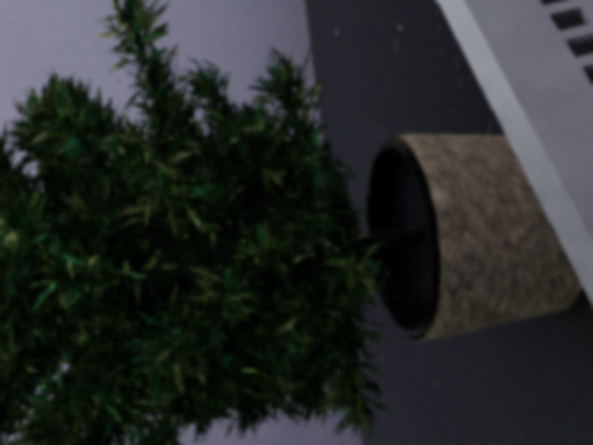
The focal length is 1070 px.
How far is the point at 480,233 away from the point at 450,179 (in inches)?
0.97

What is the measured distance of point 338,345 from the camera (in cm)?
43.2

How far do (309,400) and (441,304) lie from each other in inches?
3.11

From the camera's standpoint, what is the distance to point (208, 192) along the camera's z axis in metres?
0.403

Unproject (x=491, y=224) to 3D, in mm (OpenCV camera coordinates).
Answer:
(77, 1, 432)

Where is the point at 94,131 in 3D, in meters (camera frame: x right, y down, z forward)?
(-0.085, -0.039, 0.446)

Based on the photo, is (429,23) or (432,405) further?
(432,405)

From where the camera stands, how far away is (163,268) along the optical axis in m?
0.407

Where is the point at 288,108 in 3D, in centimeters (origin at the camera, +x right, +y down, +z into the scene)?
(-0.4, -4.9, 46.2)

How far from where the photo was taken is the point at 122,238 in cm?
39.9

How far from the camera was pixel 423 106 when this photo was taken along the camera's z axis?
2.035ft

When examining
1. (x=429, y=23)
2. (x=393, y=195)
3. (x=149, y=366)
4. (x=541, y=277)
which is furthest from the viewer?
(x=429, y=23)

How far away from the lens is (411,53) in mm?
629

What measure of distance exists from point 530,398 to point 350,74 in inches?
11.90

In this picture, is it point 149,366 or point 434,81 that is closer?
point 149,366

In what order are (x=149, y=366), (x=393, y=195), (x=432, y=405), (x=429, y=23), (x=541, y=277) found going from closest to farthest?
(x=149, y=366)
(x=541, y=277)
(x=393, y=195)
(x=429, y=23)
(x=432, y=405)

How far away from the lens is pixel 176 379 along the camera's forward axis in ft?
1.250

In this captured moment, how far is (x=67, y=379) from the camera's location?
396 millimetres

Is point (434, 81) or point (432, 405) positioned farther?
point (432, 405)

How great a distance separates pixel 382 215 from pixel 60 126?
17.3 cm

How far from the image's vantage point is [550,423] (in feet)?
1.665

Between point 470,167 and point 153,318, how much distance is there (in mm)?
142

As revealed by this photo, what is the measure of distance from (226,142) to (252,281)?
0.180ft
